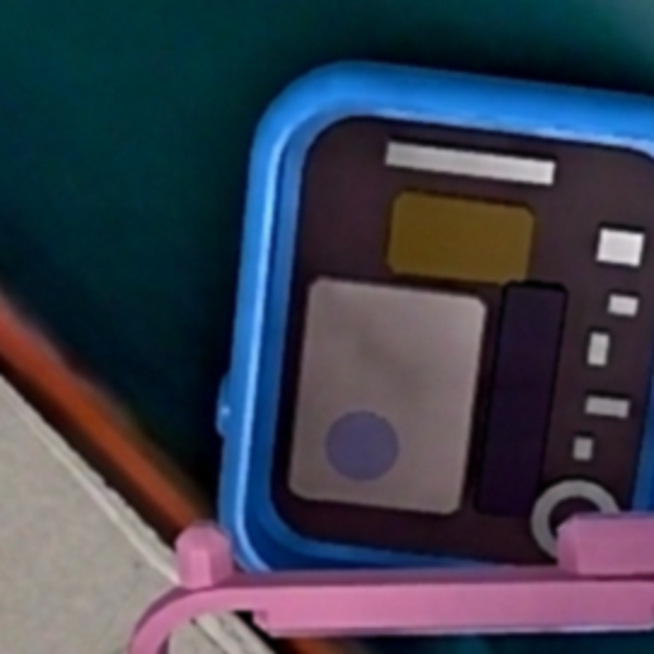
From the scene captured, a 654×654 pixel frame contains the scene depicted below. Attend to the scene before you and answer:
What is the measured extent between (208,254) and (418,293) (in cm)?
1.9

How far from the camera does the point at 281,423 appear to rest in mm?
155

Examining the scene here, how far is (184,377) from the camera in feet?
0.525

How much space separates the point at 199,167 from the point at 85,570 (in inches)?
23.42

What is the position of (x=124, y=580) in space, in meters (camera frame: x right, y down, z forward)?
(-0.080, 0.100, 0.733)

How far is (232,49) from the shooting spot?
5.91 inches

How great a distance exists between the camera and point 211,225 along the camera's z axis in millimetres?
155

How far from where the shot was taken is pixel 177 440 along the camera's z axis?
0.532 feet

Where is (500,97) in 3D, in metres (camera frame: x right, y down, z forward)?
(0.014, -0.018, 0.141)

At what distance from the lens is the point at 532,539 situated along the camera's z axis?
156 mm

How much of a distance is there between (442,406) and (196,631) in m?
0.601

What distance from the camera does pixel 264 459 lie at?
0.514ft

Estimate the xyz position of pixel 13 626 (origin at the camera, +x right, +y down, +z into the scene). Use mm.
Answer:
(-125, 119, 743)

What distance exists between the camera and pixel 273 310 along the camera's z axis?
152mm

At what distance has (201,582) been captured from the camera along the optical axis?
0.100 metres

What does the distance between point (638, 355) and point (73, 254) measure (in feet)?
0.161
